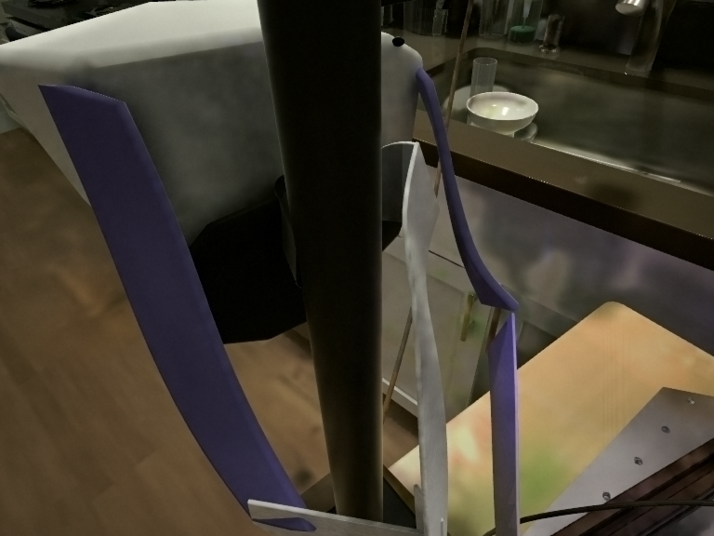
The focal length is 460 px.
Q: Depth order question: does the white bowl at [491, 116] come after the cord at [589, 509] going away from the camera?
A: Yes
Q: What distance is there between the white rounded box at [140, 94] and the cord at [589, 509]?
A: 278 millimetres
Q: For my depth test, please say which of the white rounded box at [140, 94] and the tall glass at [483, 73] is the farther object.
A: The tall glass
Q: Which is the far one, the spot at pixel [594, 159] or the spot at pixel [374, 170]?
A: The spot at pixel [594, 159]
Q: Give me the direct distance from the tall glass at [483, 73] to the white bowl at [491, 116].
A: 100 millimetres
